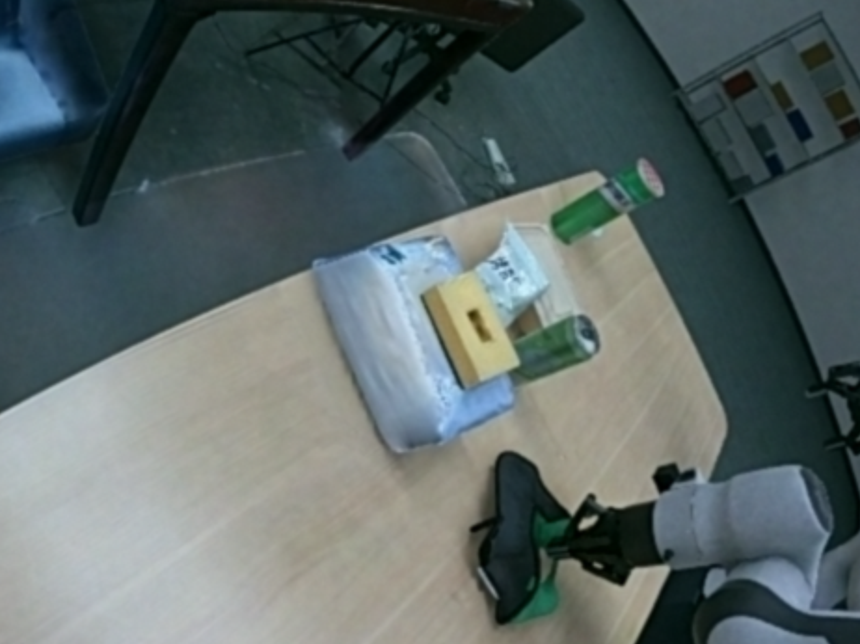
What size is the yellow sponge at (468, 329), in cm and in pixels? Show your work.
True span ≈ 10.3 cm
Edges: (446, 279), (490, 377)
Span in pixels = sqrt((490 - 446)^2 + (377 - 279)^2) = 107 px
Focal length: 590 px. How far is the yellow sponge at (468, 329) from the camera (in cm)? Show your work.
Depth = focal length * true span / span in pixels = 590 * 10.3 / 107 = 56.8 cm
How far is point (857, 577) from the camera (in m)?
0.803
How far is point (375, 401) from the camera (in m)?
0.618
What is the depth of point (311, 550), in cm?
53.4
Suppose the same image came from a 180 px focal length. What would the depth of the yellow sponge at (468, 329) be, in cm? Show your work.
Depth = focal length * true span / span in pixels = 180 * 10.3 / 107 = 17.3 cm
